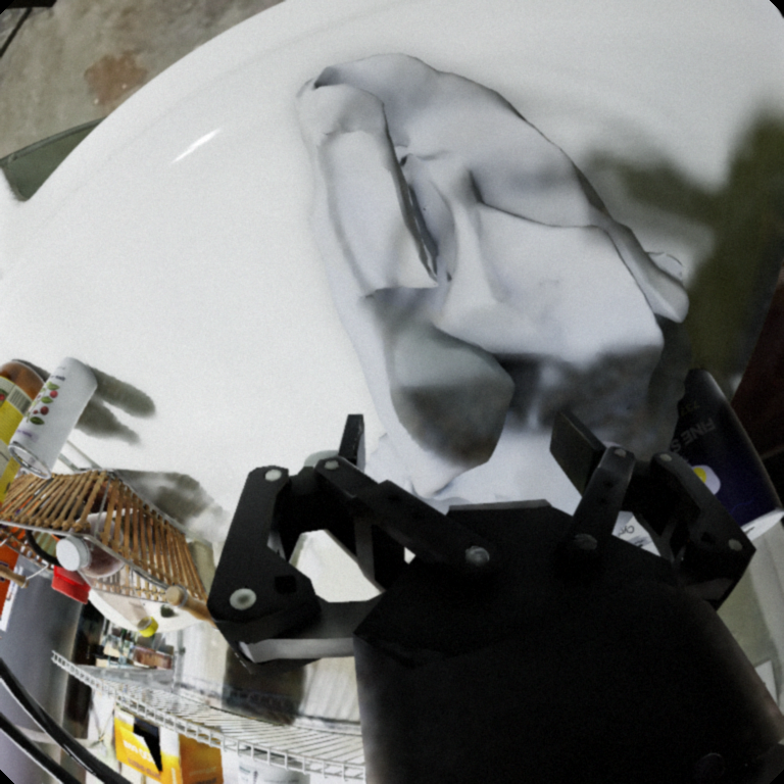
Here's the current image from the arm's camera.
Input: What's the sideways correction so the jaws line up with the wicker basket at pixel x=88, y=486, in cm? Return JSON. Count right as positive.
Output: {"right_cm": -36}
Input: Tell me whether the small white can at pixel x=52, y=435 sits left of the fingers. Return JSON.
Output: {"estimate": true}
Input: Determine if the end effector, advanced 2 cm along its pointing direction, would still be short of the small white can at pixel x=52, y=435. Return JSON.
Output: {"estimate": false}
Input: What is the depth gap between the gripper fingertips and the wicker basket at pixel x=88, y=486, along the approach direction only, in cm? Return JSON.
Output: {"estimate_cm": 9}
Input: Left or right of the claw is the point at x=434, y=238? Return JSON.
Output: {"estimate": "left"}
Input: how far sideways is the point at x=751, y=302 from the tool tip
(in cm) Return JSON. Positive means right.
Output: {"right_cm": 24}
